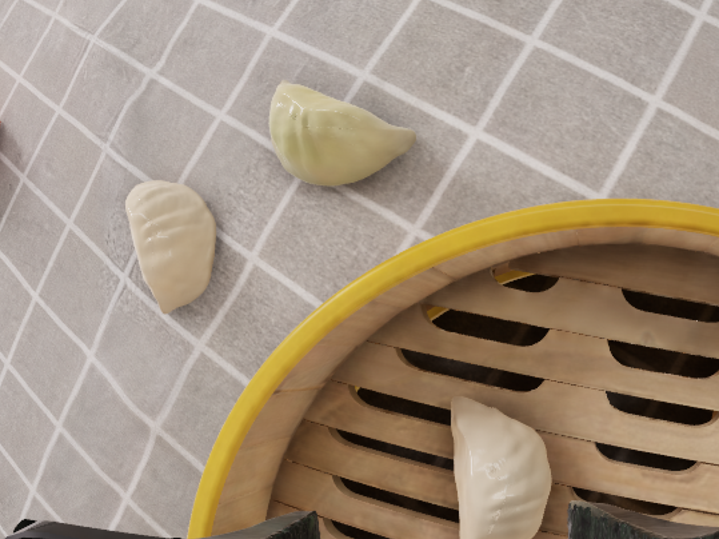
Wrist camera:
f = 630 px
From the viewpoint of this photo, the point at (700, 287) is 149 millimetres away.
The z-distance from the camera to the dumpling @ (174, 208) is 229 millimetres.
From the viewpoint, the point at (552, 3) is farther than the point at (524, 446) by approximately 54 millimetres.
The distance between the lens and the point at (64, 438) is 254 millimetres.
Of the two, the point at (712, 500) and the point at (272, 302), the farther is the point at (272, 302).
The distance of the point at (700, 287) from the dumpling @ (174, 208) is about 180 millimetres.
Measured from the camera, the point at (158, 322) is 236 millimetres away.
